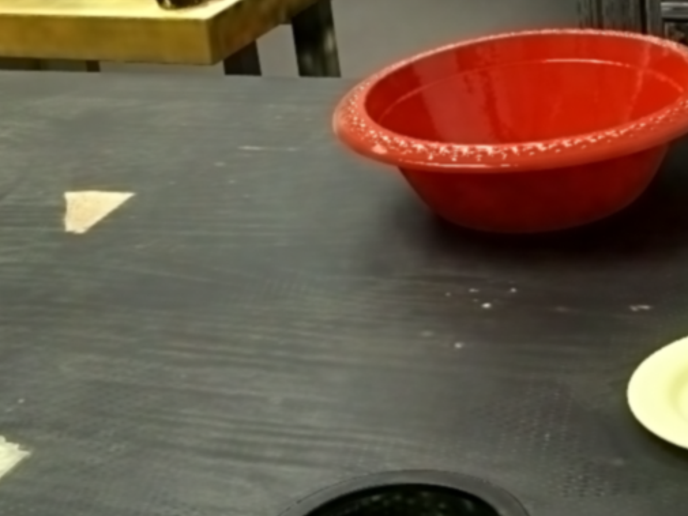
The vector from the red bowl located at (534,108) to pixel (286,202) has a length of 5.1 inches.
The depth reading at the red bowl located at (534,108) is 34.6 inches.
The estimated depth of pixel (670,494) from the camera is 23.1 inches.
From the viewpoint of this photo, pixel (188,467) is 25.4 inches away.
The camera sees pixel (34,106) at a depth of 41.5 inches.
